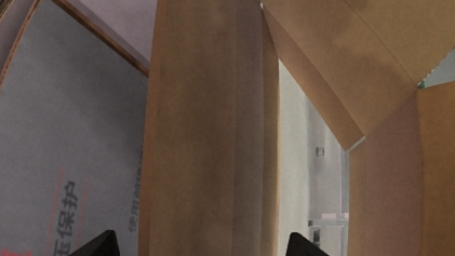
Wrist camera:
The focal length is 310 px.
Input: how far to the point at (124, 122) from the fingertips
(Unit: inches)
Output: 3.5 inches
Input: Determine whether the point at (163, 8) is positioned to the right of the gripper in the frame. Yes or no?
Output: no
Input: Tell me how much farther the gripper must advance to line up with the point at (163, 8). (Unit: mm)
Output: 16 millimetres
